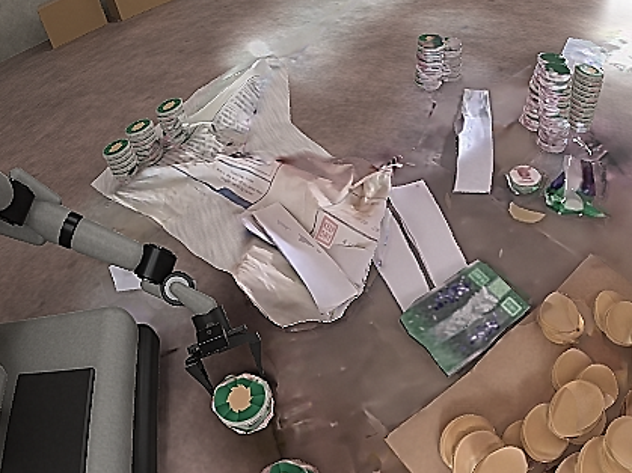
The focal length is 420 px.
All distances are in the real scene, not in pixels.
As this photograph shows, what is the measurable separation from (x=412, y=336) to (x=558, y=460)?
1.144 ft

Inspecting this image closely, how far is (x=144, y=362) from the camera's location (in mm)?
652

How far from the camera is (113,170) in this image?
1169 millimetres

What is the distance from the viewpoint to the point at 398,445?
2.036ft

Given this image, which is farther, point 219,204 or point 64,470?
point 219,204

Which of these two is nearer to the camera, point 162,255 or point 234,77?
point 162,255

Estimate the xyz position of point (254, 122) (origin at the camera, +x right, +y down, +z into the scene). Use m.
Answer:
(-0.189, -0.353, 1.271)

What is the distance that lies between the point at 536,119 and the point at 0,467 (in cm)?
143.7

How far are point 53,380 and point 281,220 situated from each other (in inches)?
24.25

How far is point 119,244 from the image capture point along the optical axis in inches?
25.54

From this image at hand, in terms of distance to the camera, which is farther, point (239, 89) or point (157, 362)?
point (239, 89)

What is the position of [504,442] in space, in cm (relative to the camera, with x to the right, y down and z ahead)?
(30.4, 32.5, 57.6)

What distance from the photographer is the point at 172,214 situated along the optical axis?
106.3cm

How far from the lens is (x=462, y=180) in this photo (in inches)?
40.07

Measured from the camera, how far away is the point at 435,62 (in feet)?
4.183

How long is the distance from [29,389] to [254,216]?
0.624 metres

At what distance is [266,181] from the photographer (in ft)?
3.539

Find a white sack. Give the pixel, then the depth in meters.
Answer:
(263, 154), 1.104 meters
